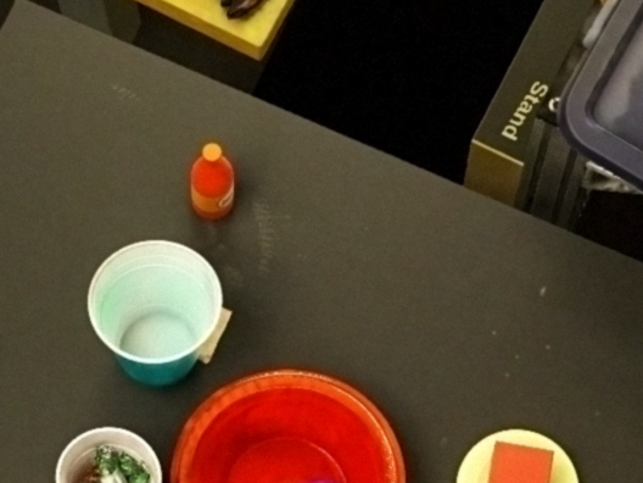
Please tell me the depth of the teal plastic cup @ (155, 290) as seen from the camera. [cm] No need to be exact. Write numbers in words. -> Two hundred sixty-eight centimetres.
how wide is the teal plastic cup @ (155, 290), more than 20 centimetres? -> No.
